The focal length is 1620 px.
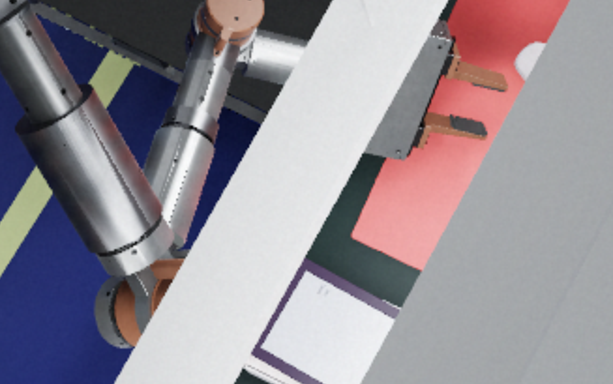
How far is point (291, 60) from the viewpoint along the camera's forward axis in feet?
5.209

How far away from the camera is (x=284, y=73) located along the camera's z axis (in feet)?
5.223

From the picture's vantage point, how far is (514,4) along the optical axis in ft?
5.763

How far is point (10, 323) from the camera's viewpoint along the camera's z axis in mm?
2533

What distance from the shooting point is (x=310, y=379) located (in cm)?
163.8

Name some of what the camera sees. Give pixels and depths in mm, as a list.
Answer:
- white box (263,371): 1656 mm
